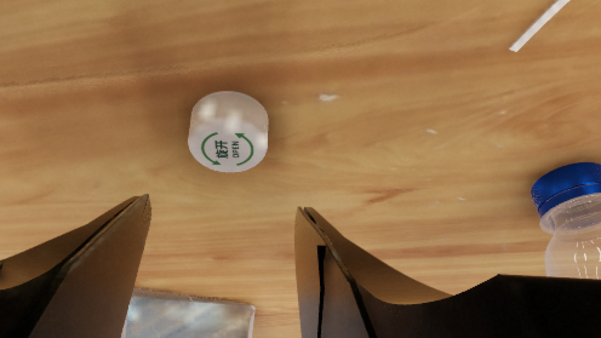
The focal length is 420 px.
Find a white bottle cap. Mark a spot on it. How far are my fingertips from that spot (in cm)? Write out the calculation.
Where the fingertips would meet: pixel (223, 197), depth: about 14.2 cm
White bottle cap: pixel (234, 119), depth: about 14.4 cm
Ahead = object depth - fingertip depth = 14.4 - 14.2 = 0.2 cm
Right of the fingertips: about 0.4 cm
Down from the fingertips: about -2.7 cm
Total distance = sqrt(ahead^2 + right^2 + down^2) = sqrt(0.2^2 + 0.4^2 + (-2.7)^2) = 2.7 cm
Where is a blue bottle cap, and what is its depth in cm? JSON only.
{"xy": [595, 171], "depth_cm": 17.3}
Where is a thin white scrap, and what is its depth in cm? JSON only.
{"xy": [516, 44], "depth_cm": 13.1}
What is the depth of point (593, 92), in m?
0.148
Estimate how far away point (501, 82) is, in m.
0.146
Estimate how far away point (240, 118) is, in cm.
14.5
